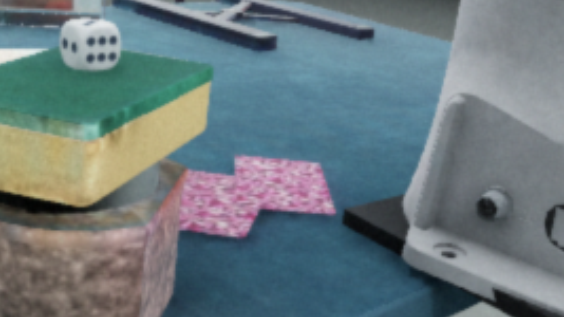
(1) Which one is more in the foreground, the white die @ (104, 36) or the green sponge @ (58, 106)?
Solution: The green sponge
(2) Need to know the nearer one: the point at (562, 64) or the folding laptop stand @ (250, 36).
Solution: The point at (562, 64)
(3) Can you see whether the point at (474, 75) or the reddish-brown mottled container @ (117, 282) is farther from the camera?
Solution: The point at (474, 75)
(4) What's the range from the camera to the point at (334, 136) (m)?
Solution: Around 0.634 metres
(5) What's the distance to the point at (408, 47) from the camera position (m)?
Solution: Around 0.990 metres
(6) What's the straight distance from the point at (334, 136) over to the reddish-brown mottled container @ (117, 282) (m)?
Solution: Around 0.344 metres
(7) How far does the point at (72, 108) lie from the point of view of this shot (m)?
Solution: Around 0.283 metres
